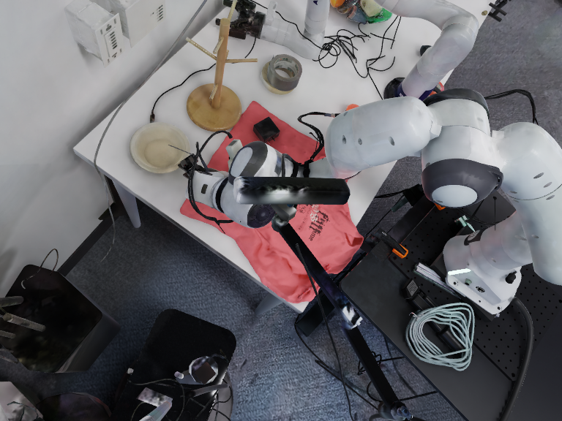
The distance from the camera to the beige tape roll located at [268, 87] is four feet.
Out of point [322, 167] and the cream bowl located at [144, 145], the one further from the camera is the cream bowl located at [144, 145].
The vector from the grey tape roll located at [279, 60] to point [160, 385] has a length of three feet.
The scene depth at point [328, 17] is five feet.
Looking through the camera, the wooden mug tree located at [208, 104] is about four feet away.
